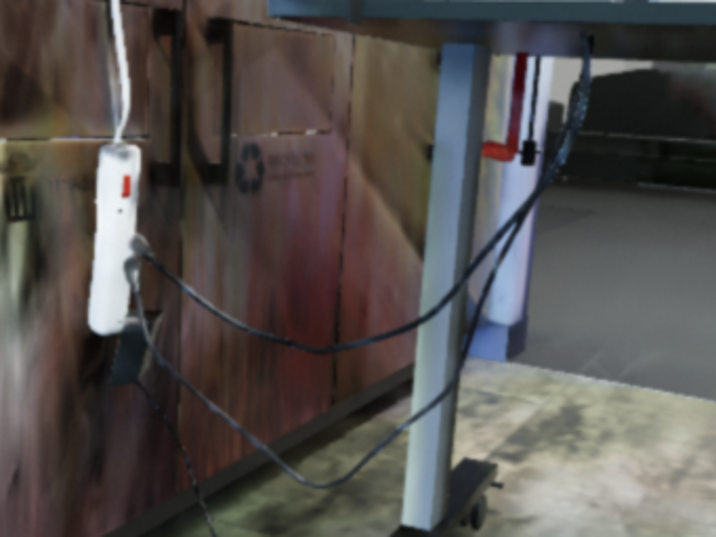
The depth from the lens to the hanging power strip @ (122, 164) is 1.07 meters.
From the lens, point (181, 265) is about 1.29 meters away.
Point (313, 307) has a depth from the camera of 1.64 meters.
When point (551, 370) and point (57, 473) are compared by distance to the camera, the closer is point (57, 473).
